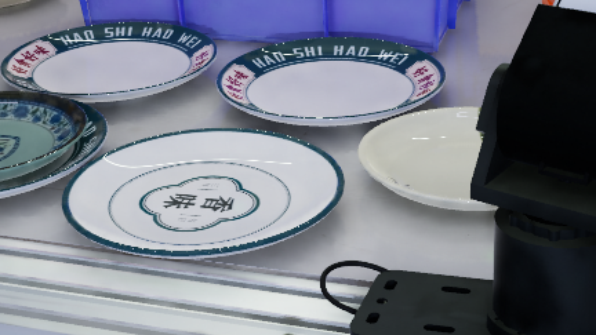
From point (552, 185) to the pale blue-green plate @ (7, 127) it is 46.1 cm.
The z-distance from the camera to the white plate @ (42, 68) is 97.2 cm.
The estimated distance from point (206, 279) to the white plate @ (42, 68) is 37.6 cm.
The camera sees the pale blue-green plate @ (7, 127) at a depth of 84.5 cm.
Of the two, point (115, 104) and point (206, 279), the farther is point (115, 104).
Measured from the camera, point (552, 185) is 53.3 cm away.
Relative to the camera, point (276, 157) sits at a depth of 77.9 cm.
